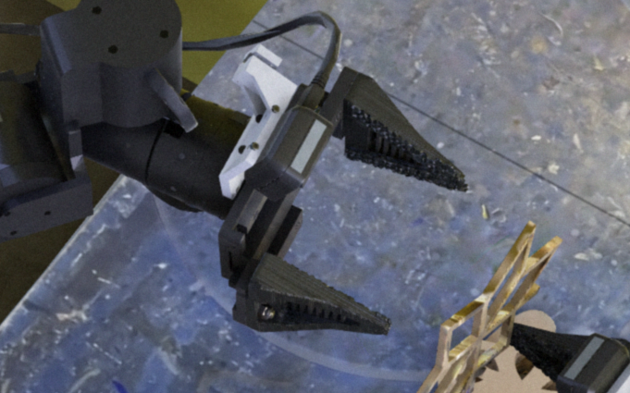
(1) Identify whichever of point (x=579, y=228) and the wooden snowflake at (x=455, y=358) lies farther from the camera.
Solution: Point (x=579, y=228).
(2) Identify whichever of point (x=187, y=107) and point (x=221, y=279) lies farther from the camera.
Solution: Point (x=221, y=279).
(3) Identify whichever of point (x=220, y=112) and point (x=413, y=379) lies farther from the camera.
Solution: Point (x=413, y=379).
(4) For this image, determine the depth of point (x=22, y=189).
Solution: Around 126 centimeters.
